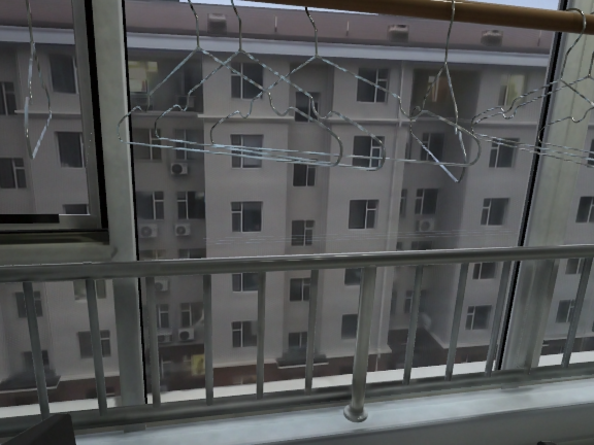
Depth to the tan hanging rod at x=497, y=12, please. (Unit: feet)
1.9

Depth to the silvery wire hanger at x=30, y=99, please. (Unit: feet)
1.4

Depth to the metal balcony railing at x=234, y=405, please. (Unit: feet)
4.0

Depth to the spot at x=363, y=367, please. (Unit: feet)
4.1

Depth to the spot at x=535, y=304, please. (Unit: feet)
4.4

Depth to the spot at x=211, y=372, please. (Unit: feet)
3.9

